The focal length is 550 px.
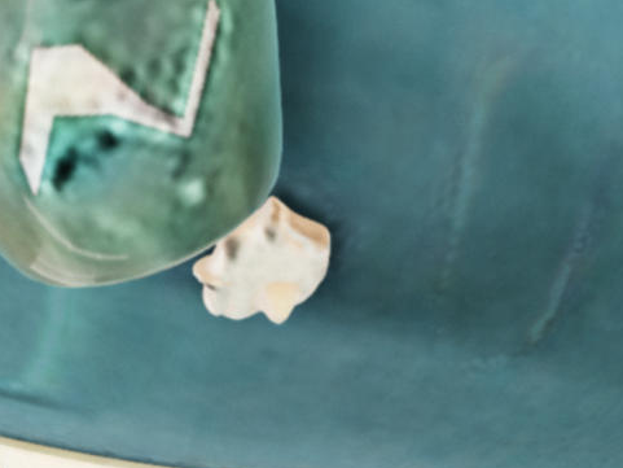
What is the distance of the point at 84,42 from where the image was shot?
0.257 feet

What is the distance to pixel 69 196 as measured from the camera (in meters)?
0.091

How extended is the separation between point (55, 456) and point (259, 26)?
26.2 cm

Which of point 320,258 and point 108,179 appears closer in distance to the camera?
point 108,179

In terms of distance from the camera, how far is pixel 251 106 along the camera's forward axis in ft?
0.349

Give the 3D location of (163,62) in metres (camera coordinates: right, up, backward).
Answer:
(-0.024, 0.029, -0.086)

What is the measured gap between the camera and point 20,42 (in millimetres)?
77

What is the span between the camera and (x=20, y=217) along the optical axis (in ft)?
0.307

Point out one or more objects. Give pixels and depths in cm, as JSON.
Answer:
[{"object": "green bottle", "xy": [62, 108], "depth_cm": 8.2}]

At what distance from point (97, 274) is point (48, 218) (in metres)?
0.017

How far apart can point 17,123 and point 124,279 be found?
40mm

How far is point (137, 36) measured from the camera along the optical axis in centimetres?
8.2

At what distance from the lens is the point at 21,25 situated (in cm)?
7.6

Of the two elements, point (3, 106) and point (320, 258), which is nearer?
point (3, 106)

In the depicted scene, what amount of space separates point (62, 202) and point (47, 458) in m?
0.236

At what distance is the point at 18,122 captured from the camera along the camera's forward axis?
82mm

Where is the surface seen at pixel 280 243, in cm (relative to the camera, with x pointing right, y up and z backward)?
(-1.0, -0.3, -17.6)
